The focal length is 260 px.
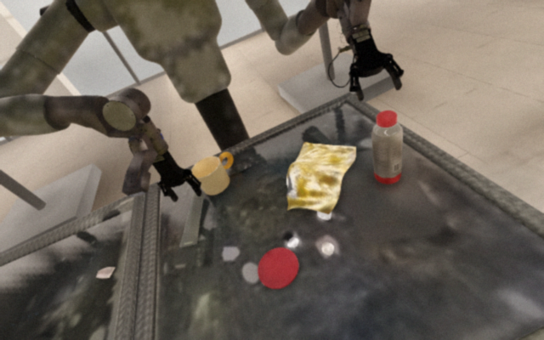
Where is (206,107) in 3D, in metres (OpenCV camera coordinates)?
(-0.223, -0.212, 0.869)

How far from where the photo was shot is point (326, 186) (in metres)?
0.647

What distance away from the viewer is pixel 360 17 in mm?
538

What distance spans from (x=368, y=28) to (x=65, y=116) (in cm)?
67.9

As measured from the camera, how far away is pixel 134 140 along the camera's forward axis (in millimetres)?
543

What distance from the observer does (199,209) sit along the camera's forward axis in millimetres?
719

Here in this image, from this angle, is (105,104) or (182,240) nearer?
(105,104)

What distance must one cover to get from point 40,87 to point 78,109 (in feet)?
0.642

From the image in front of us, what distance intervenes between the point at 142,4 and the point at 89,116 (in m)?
0.314

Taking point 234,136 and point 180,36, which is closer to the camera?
point 180,36

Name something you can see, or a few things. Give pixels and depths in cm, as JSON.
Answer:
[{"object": "cream mug", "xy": [217, 181], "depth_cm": 73.8}, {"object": "grey cream tube", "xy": [195, 209], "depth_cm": 71.3}, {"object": "red round coaster", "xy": [281, 274], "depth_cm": 52.4}, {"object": "yellow wavy sheet", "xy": [305, 192], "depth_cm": 65.0}]

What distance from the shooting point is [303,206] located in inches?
24.46

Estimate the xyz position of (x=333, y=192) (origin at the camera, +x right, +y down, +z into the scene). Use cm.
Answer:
(15.1, 5.5, 62.7)

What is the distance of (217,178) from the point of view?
28.88 inches

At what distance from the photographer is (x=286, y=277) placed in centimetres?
51.7

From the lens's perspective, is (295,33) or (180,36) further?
(295,33)

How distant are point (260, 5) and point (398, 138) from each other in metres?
0.588

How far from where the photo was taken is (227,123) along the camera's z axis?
920 millimetres
